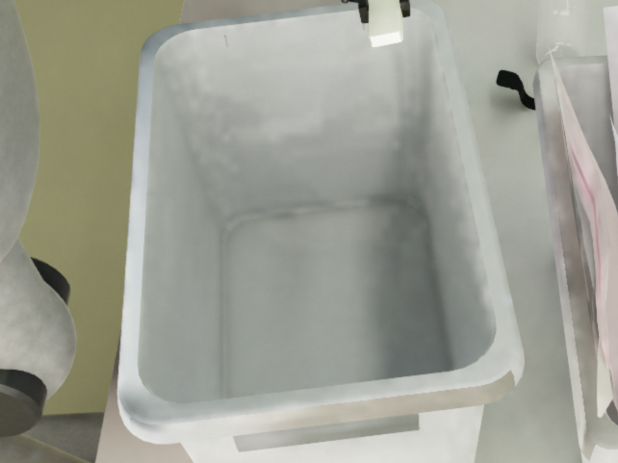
Is the camera more than 20 inches away from the storage bin at (x=271, y=163)? (Y/N) -> Y
how far behind point (x=383, y=42), depth-wise, is point (x=254, y=361)? (in inches) -> 6.5 inches
Which is the more faraway one, the white eraser at (x=391, y=12) or point (x=416, y=274)? -> Point (x=416, y=274)
Which is more close to camera, point (x=476, y=280) or point (x=152, y=54)? -> Point (x=476, y=280)
From this vantage point, how far off is point (x=463, y=361)? (in inches) -> 39.7 inches
what is distance of point (x=146, y=71) to the camera
(in inches) -> 40.4 inches
Measure the white eraser at (x=391, y=12) to the storage bin at (x=271, y=163), straight line. (in inches) -> 10.6 inches
